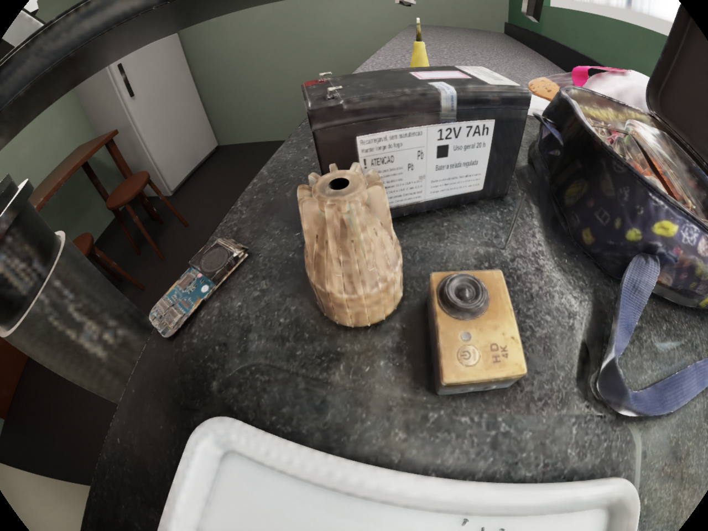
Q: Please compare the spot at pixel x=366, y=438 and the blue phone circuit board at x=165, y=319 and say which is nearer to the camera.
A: spot at pixel x=366, y=438
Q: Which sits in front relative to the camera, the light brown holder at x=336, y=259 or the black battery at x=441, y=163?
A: light brown holder
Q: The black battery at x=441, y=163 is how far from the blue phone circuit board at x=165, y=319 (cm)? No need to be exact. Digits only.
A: 22
